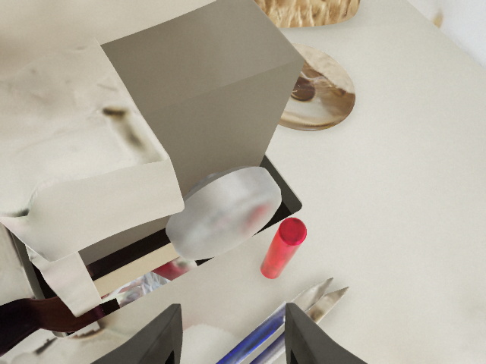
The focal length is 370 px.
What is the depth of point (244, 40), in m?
0.17
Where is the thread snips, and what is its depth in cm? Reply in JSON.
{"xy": [274, 321], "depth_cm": 20.4}
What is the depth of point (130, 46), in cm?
15.8
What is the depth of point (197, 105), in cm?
15.7
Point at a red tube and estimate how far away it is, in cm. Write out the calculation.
Position in the image: (281, 252)
Edge pixels: (271, 242), (294, 254)
Size in the image = sqrt((294 - 271)^2 + (254 - 242)^2) = 26 px
Actual size ≈ 1.3 cm
Distance = focal length * actual size / size in the image = 370 * 1.3 / 26 = 18.5 cm
